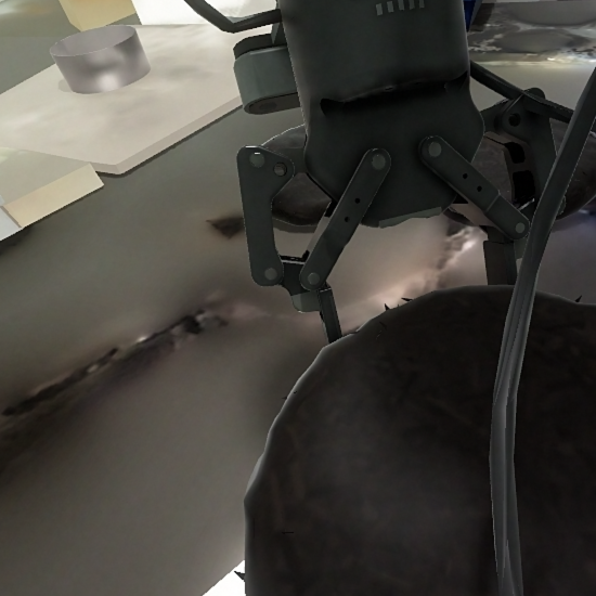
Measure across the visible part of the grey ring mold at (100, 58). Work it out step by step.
True size ≈ 15.5 cm
Opposite edges: (61, 72), (142, 45)
Size in pixels = √((142 - 61)² + (72 - 45)²) = 85 px
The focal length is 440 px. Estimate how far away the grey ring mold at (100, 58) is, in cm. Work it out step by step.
Distance = focal length × true size / size in pixels = 440 × 15.5 / 85 = 80.2 cm
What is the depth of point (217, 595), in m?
0.260
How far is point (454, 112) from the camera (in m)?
0.195
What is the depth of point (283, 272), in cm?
19.8
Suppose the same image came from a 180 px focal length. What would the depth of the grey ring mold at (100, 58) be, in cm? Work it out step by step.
Distance = focal length × true size / size in pixels = 180 × 15.5 / 85 = 32.8 cm
